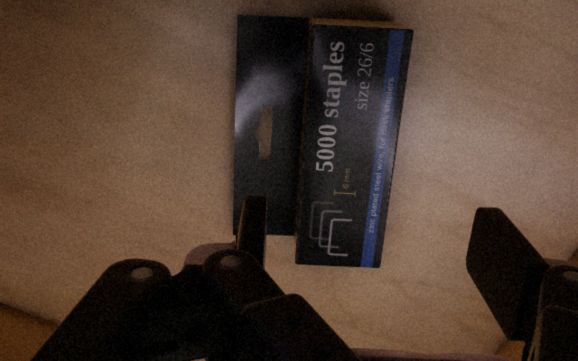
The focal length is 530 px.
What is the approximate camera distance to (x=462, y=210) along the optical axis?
27.4cm

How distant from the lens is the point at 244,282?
0.11 m

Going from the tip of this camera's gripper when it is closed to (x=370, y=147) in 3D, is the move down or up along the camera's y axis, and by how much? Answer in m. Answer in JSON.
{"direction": "up", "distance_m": 0.027}

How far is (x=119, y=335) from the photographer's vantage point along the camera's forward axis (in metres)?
0.10

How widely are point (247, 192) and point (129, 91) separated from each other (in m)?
0.07

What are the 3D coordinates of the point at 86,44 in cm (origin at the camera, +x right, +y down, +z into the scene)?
(-9.2, -6.2, 24.2)

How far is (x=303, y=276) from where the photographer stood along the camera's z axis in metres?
0.29

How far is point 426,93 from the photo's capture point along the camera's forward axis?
0.823 ft

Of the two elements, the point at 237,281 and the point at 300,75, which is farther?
the point at 300,75

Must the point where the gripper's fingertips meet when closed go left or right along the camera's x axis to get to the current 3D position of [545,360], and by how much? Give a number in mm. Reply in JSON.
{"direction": "right", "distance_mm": 17}

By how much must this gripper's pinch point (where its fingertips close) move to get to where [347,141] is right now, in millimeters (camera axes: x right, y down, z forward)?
(0, -30, 56)

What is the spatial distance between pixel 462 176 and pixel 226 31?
13.5 centimetres

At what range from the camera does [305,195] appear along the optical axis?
236 millimetres

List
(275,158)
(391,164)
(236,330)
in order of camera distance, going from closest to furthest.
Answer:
(236,330) < (391,164) < (275,158)

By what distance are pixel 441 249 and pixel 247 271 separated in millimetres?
192

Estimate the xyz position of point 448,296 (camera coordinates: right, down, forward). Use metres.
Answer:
(0.088, 0.064, 0.294)

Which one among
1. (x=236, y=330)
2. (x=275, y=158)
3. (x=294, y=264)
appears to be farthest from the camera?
(x=294, y=264)

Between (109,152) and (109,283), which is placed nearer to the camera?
(109,283)

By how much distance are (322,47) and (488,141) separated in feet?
0.34

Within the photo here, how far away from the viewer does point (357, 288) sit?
0.957 ft

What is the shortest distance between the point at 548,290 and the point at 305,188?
13.2 centimetres

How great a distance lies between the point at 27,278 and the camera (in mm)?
288

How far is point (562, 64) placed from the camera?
0.25 meters

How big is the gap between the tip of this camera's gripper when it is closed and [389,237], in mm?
114

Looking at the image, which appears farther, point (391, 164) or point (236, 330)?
point (391, 164)

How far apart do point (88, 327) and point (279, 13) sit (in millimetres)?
177

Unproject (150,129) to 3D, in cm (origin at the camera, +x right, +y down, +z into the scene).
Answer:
(-6.7, -2.5, 25.7)
